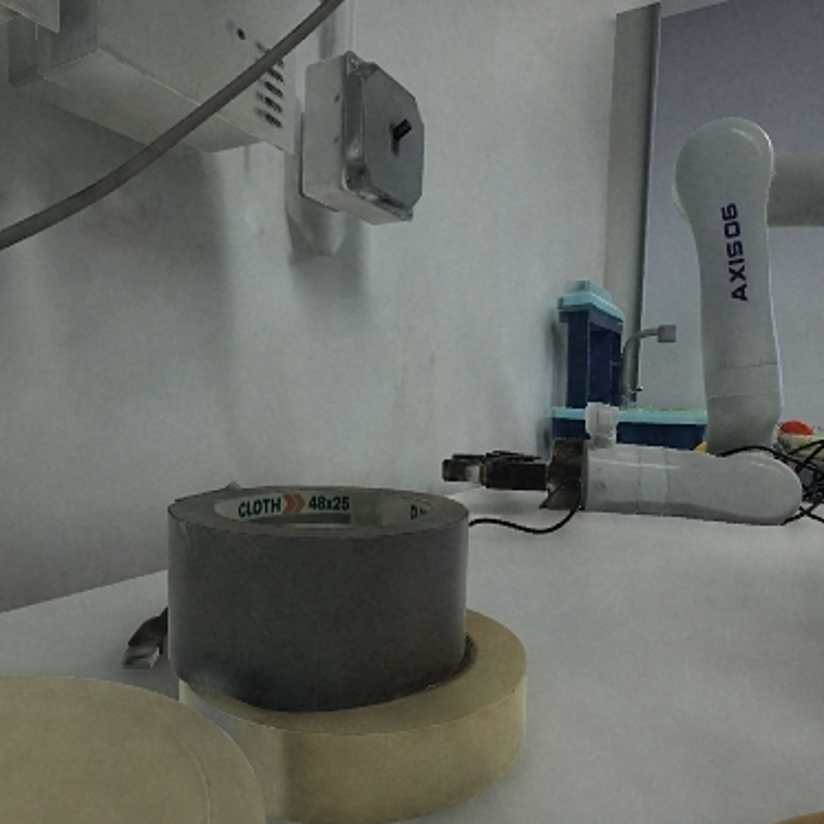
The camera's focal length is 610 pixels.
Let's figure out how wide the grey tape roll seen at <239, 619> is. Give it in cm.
9.1 cm

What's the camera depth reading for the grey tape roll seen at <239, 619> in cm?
17.0 cm

